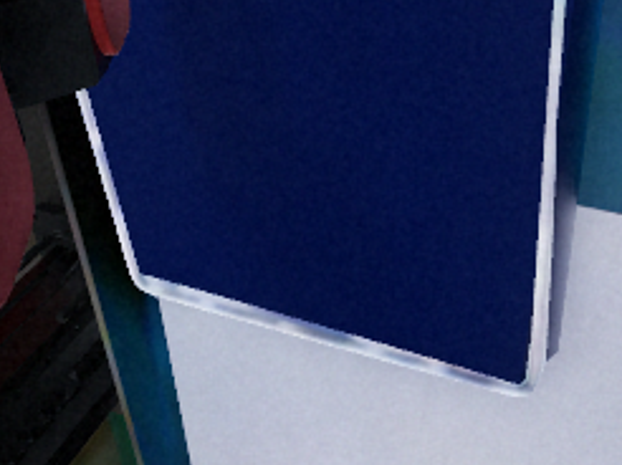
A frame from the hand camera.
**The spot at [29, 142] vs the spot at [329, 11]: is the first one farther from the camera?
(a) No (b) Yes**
(b)

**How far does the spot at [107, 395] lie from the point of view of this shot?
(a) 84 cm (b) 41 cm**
(a)

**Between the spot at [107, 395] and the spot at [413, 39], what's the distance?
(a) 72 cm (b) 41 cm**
(a)

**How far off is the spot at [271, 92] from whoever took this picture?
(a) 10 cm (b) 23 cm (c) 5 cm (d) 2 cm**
(b)

